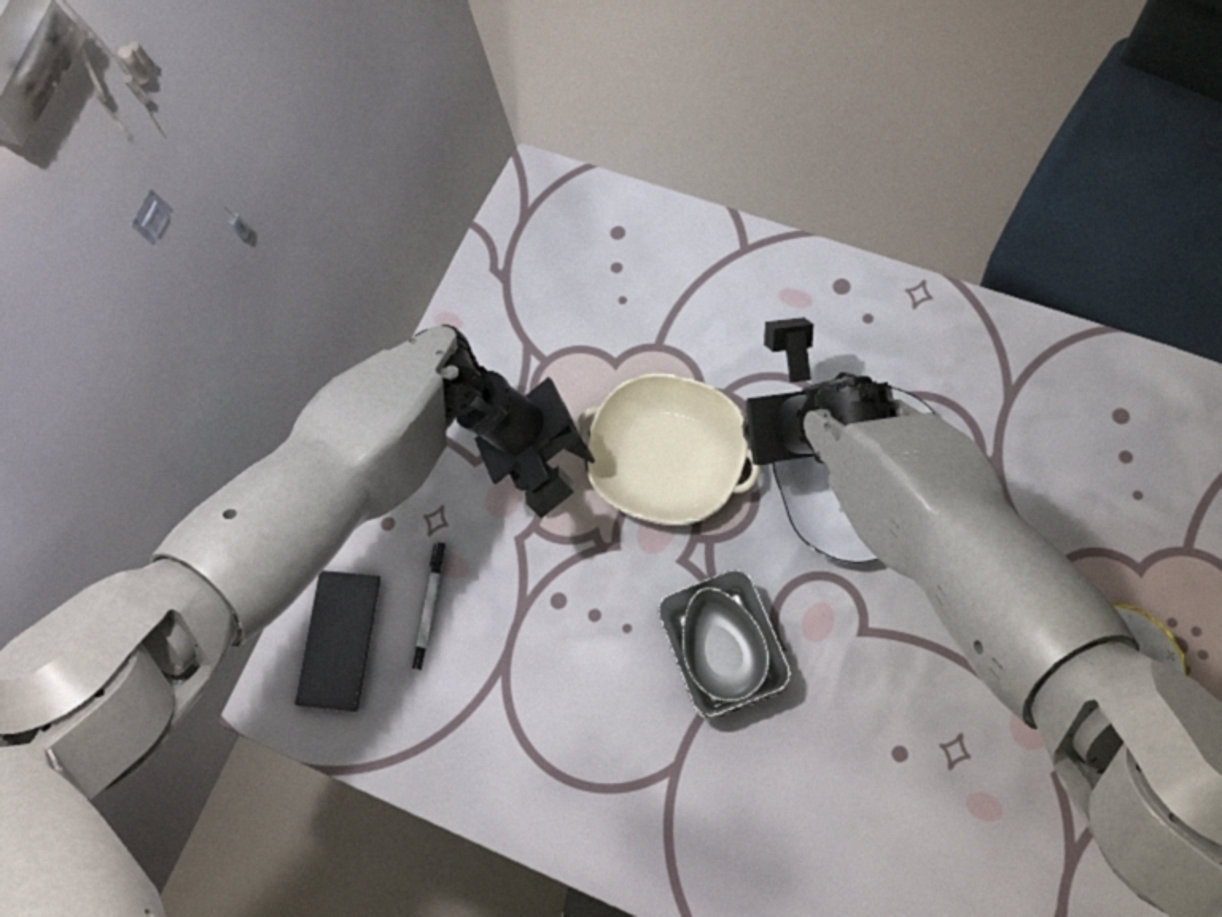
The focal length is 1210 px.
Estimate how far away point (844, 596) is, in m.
1.279
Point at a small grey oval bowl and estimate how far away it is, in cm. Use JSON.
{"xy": [721, 636], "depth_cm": 125.5}
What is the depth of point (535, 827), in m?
1.240
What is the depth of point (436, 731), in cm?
128.3
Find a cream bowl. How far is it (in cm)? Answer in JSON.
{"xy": [684, 425], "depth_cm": 135.7}
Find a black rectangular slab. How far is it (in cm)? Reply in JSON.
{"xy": [331, 612], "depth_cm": 132.9}
